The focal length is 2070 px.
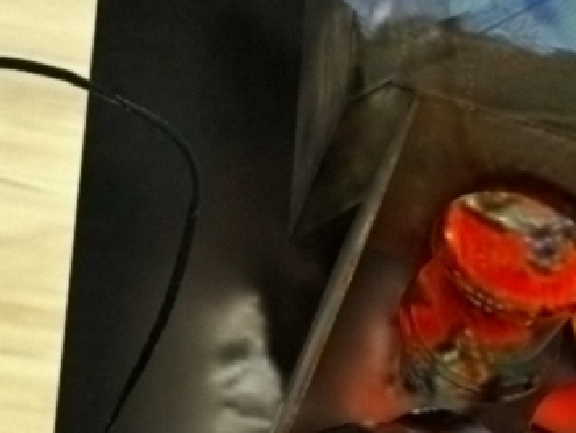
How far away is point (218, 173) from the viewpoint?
1.79 m

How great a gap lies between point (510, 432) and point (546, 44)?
0.32 meters

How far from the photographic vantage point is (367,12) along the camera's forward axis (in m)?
1.65

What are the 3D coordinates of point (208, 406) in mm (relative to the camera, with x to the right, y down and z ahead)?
(-63, 152, 1662)

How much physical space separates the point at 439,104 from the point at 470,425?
251 mm

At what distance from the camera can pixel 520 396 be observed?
163.4 centimetres

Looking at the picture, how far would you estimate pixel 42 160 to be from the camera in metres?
0.71

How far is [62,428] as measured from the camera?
63.72 inches

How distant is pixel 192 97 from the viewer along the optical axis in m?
1.84

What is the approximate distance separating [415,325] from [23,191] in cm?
95.0

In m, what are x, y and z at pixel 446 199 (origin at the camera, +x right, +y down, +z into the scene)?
(0.130, -0.014, 1.712)

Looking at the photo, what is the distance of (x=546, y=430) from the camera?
1.52 metres

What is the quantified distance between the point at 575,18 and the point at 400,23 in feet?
0.77

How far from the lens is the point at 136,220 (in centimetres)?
174.7

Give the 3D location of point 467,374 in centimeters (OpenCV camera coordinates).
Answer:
(13.8, 12.1, 160.9)

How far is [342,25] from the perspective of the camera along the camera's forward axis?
1.70 m
